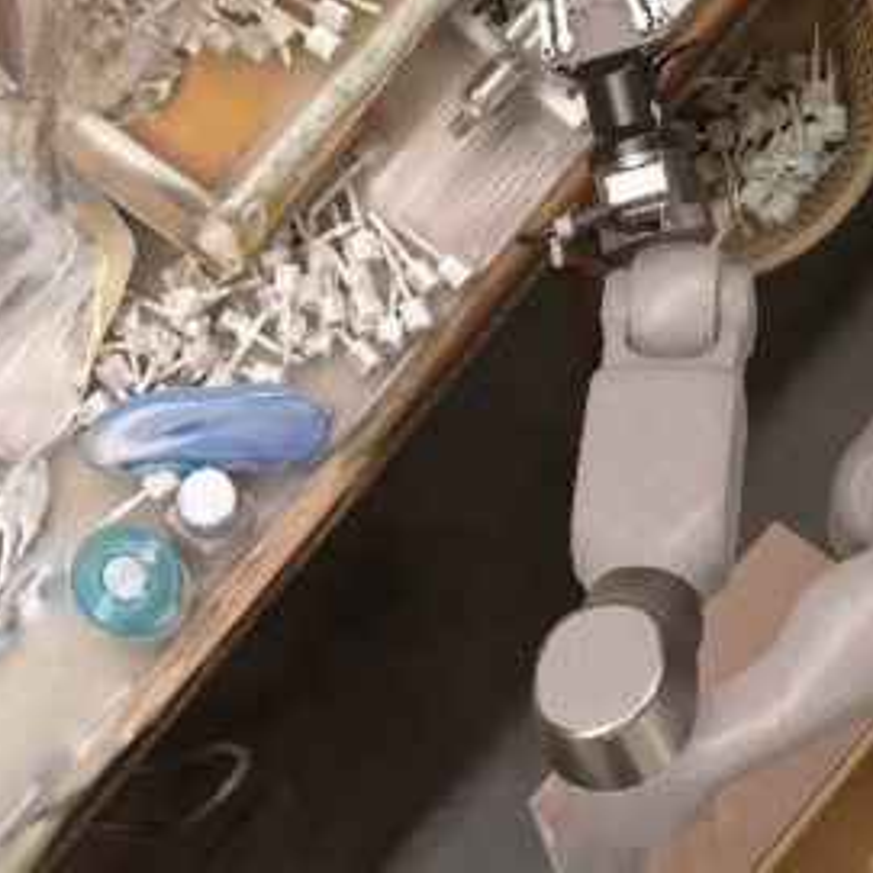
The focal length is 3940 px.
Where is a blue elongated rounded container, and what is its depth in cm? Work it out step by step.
Location: (243, 439)
Opposite edges: (80, 434), (331, 423)
Apparent size = √((331 − 80)² + (434 − 423)²) = 251 px
True size ≈ 17.9 cm
Distance = focal length × true size / apparent size = 3940 × 17.9 / 251 = 281.0 cm
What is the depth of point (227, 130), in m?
2.794
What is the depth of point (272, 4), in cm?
279.2
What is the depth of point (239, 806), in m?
3.480
